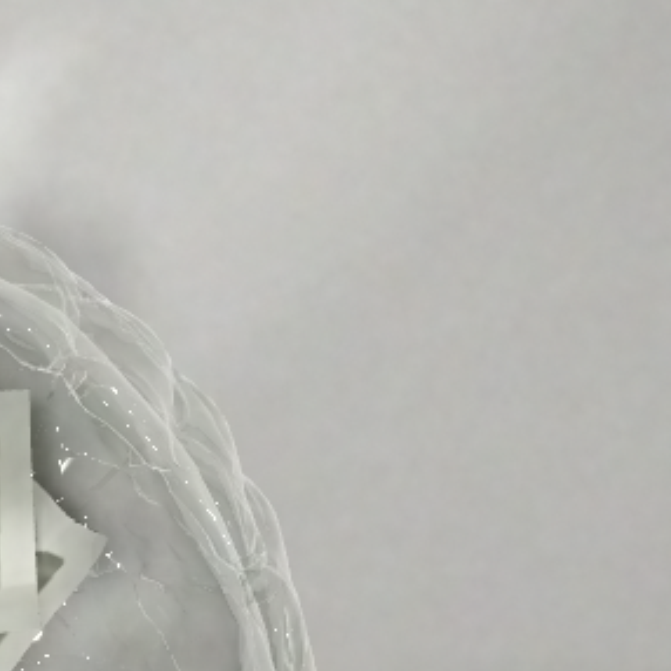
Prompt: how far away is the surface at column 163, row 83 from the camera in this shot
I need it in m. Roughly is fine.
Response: 0.15m

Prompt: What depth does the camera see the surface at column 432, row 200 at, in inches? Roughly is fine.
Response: 6in

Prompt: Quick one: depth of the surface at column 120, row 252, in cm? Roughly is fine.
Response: 16cm

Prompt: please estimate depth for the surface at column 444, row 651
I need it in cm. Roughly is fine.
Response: 18cm

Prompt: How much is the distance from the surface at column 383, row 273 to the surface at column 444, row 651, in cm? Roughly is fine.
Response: 6cm

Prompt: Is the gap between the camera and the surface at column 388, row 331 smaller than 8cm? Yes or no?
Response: no

